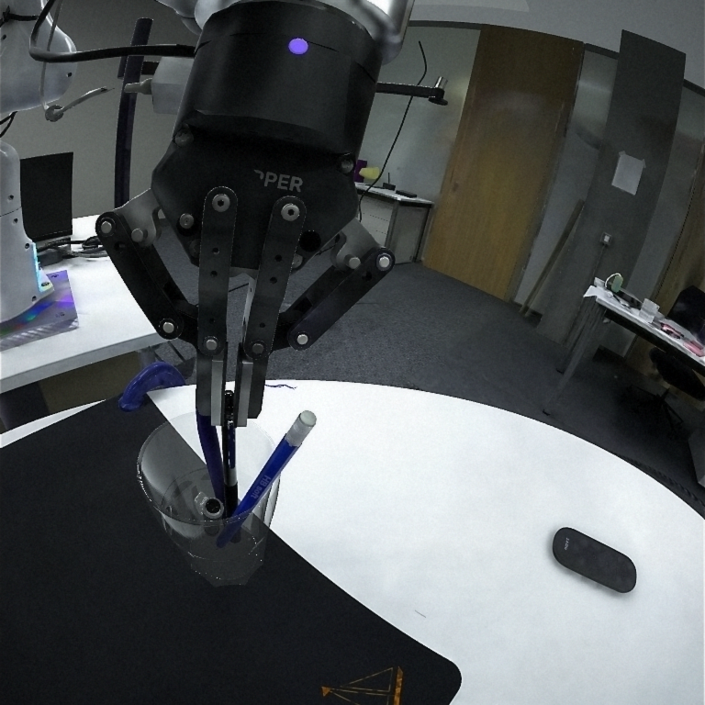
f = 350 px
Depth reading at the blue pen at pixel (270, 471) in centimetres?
14.7 cm
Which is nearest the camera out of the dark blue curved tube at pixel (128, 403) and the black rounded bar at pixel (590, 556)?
The black rounded bar
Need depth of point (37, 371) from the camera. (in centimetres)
30.6 cm
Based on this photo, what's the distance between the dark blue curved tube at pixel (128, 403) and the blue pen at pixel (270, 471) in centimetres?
27.3 cm
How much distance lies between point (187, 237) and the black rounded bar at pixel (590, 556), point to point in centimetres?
41.8 cm
